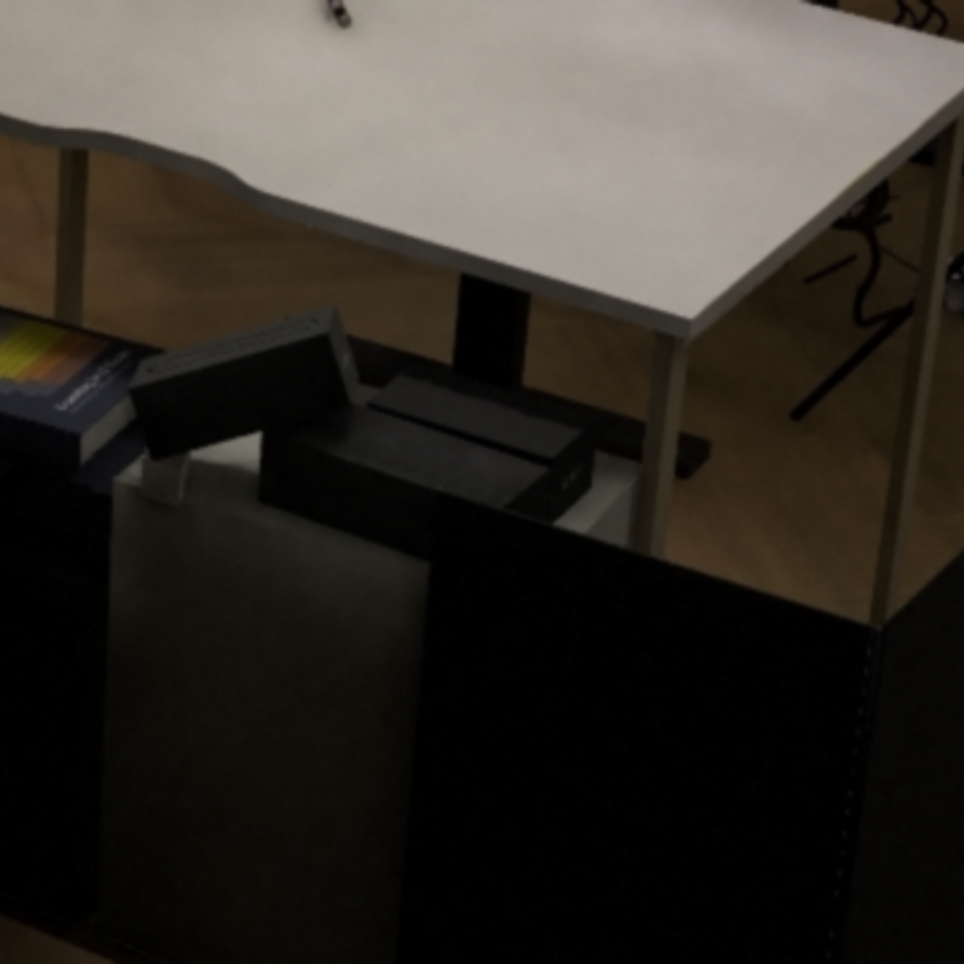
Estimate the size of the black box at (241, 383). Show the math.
Real size ≈ 20.9 cm
Edge pixels: (137, 413), (350, 353)
Size in pixels = sqrt((350 - 137)^2 + (413 - 353)^2) = 221 px
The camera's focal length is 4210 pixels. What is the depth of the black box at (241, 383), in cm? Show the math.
Depth = focal length * real size / size in pixels = 4210 * 20.9 / 221 = 398.1 cm
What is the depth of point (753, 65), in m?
4.47
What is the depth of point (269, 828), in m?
4.09
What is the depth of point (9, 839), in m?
4.26
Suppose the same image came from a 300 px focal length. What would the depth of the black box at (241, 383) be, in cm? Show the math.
Depth = focal length * real size / size in pixels = 300 * 20.9 / 221 = 28.4 cm
